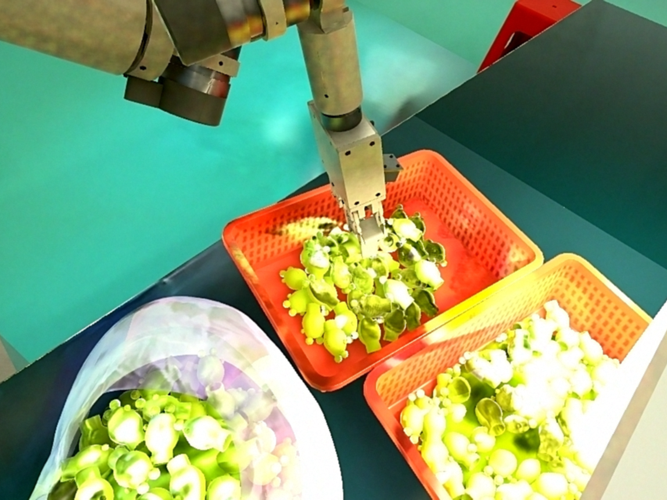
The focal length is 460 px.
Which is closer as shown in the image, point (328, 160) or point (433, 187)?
point (328, 160)

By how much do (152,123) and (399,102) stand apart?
1.168 meters

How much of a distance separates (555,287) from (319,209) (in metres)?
0.386

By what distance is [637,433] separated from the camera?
0.223m

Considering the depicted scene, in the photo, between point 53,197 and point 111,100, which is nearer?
point 53,197

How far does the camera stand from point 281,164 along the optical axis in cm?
196.3

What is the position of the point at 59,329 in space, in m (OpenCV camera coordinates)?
(-0.831, 0.241, 1.435)

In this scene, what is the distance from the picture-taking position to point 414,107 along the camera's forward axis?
7.538ft

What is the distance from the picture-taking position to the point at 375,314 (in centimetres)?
64.4

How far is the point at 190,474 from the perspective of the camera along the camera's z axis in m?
0.448

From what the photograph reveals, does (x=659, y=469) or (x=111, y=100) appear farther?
(x=111, y=100)

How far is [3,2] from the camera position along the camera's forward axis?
14.63 inches

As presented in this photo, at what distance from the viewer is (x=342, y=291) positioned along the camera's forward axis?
70.2 cm

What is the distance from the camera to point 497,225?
2.346 feet

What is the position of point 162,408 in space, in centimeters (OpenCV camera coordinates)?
(-18.1, 16.9, 49.9)

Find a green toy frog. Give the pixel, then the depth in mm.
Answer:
(403, 298), 656 mm

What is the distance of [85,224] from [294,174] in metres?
0.796

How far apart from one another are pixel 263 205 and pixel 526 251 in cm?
127.4
